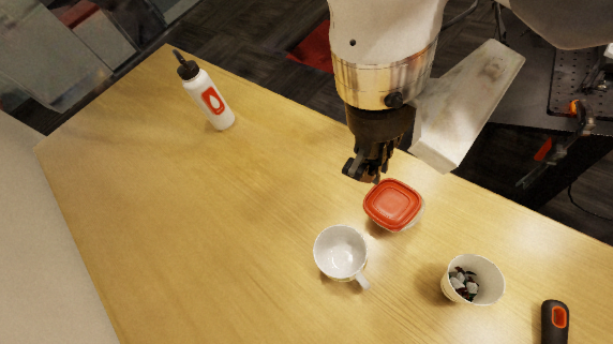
1. Depth estimate for the red lid at [403, 206], please. [mm] Reply in plain English.
From the lens, the red lid at [403, 206] is about 548 millimeters away.
2. What's the red lid at [403, 206]'s width? [mm] Reply in plain English.
The width of the red lid at [403, 206] is 113 millimeters.
3. From the camera's point of view, is the white cup at [492, 294] or the white bottle at [207, 101] farther away? Reply in plain English.
Ranking the white bottle at [207, 101] and the white cup at [492, 294] by depth, the farther comes out as the white bottle.
